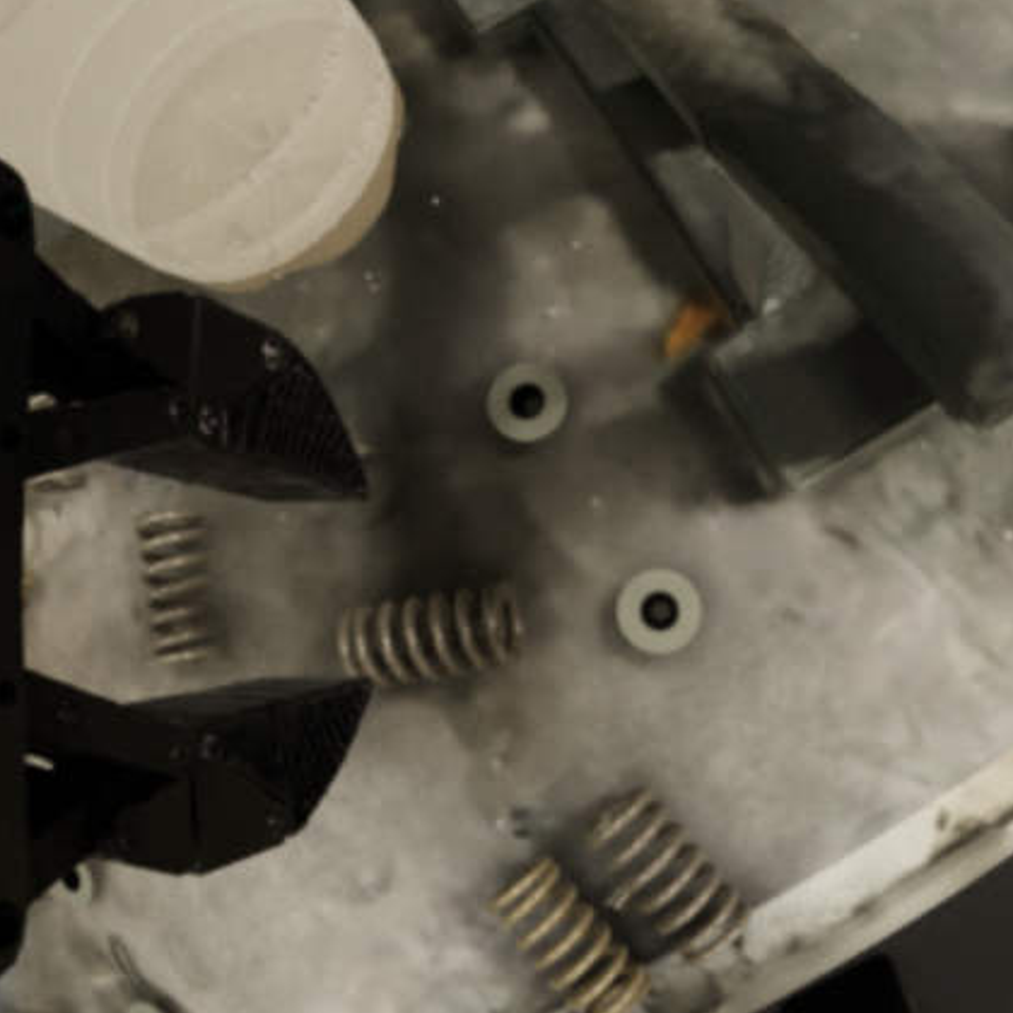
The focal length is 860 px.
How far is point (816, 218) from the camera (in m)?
0.131
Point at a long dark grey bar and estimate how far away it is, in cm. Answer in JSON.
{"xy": [794, 162], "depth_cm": 13.6}
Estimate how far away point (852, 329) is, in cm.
23.8
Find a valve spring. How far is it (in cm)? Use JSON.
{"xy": [367, 621], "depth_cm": 26.8}
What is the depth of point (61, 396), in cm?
11.7
